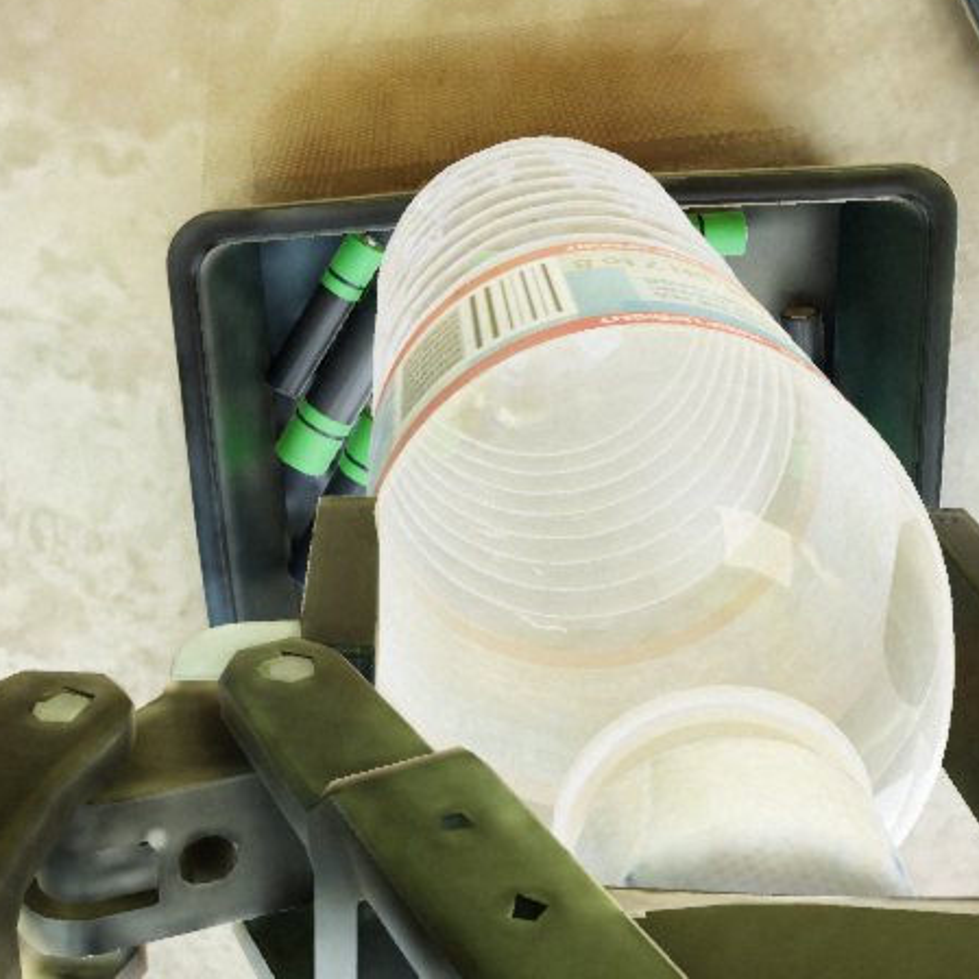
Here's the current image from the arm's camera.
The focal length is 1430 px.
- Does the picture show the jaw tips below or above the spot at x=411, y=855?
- The jaw tips appear above the spot at x=411, y=855 in the picture.
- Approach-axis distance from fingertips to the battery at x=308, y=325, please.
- The battery at x=308, y=325 is 181 millimetres ahead.
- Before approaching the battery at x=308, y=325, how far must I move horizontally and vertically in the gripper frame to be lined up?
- The gripper should go 49 millimetres to the left and 25 millimetres down.
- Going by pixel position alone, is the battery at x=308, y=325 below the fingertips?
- No.
